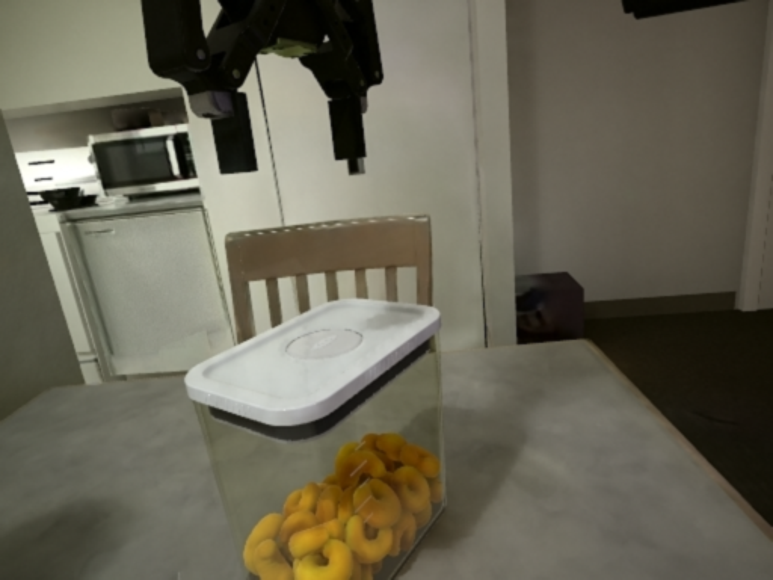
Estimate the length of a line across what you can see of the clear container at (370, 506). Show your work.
Actual size ≈ 15.3 cm
Edges: (223, 509), (443, 447)
Apparent size = √((443 − 223)² + (509 − 447)²) = 229 px
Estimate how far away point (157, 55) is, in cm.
21.5
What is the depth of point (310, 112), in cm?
191.3
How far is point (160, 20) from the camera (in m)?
0.210
